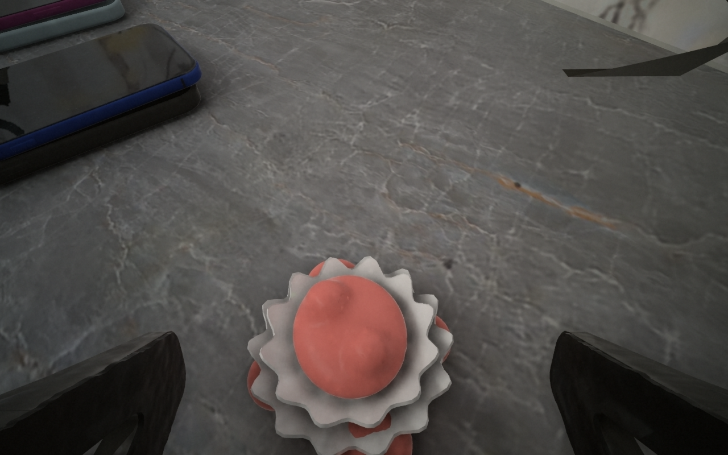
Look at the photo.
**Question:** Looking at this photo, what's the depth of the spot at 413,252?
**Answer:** Around 155 mm

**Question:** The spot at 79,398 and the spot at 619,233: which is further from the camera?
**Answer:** The spot at 619,233

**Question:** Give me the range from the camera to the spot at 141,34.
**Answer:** Around 227 mm

